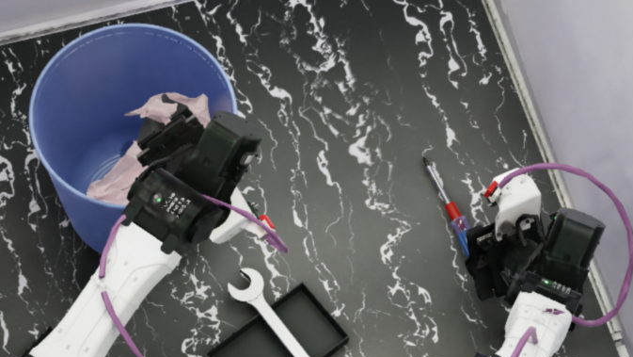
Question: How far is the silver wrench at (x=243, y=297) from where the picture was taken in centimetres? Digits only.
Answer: 219

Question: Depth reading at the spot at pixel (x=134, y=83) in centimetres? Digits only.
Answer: 219

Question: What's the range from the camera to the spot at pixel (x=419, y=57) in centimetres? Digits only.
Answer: 240

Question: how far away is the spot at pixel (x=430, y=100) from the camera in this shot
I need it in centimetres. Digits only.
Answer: 237

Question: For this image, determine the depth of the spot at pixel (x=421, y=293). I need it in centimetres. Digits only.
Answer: 225

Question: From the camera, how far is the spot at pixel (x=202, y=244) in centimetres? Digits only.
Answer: 226

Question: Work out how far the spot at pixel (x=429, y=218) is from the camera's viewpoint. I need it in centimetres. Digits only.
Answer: 229

